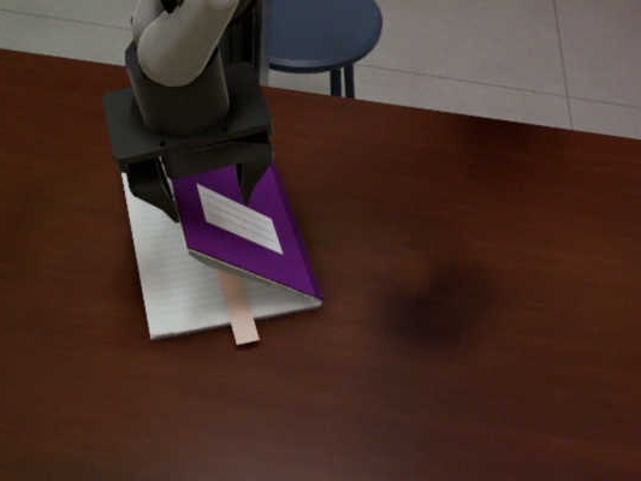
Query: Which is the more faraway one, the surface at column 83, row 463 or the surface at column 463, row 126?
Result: The surface at column 463, row 126
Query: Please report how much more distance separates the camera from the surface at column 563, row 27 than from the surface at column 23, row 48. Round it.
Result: 30 cm
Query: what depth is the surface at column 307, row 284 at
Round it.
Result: 61 cm
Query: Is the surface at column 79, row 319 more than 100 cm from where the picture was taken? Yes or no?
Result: No
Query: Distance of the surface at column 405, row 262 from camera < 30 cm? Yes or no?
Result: No
